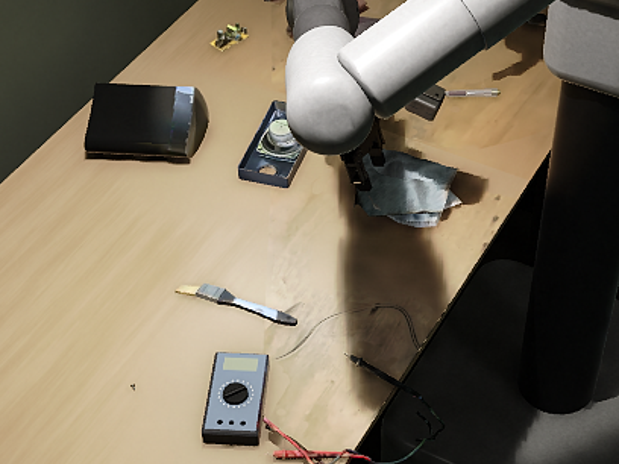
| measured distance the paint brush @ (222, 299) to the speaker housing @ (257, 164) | 0.3 meters |
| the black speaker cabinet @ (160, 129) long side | 0.2 meters |
